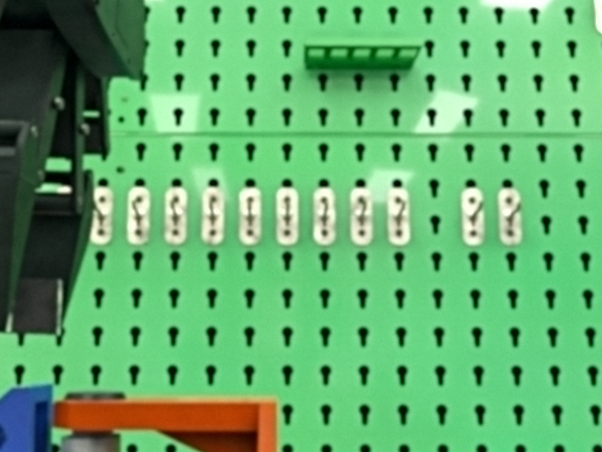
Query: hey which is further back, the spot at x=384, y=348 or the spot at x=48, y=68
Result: spot at x=384, y=348
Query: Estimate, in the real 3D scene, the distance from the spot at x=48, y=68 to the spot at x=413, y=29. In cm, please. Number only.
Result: 87.0
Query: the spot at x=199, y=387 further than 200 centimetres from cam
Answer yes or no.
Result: No.
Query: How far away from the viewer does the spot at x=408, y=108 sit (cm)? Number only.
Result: 102.8
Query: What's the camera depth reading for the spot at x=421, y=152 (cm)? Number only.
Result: 101.8
